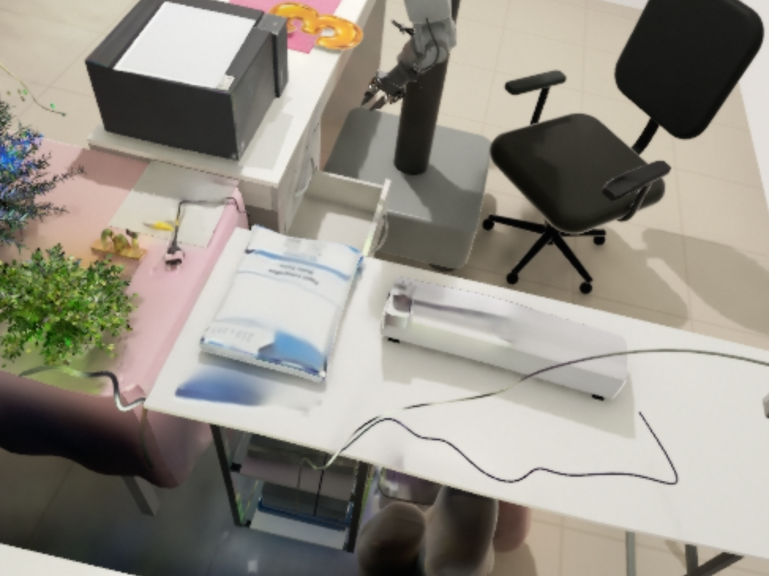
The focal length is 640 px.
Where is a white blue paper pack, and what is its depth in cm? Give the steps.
Pixel: (286, 306)
Edge pixels: (229, 283), (340, 318)
Span in the image = √((340 − 229)² + (318 − 283)²) = 116 px
Physical span ≈ 23.5 cm
Depth = focal length × physical span ÷ span in the image = 640 × 23.5 ÷ 116 = 129.7 cm
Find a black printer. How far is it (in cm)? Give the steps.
Pixel: (161, 104)
Edge pixels: (91, 50), (282, 93)
Span in the image = √((282 − 91)² + (93 − 50)²) = 196 px
Physical span ≈ 44.8 cm
Depth = focal length × physical span ÷ span in the image = 640 × 44.8 ÷ 196 = 146.3 cm
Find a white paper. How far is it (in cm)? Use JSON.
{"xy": [187, 54], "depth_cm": 141.3}
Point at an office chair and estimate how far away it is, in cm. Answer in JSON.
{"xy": [573, 153], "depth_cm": 220.0}
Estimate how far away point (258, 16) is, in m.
1.550
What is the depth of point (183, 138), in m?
1.464
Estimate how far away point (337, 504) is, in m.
1.593
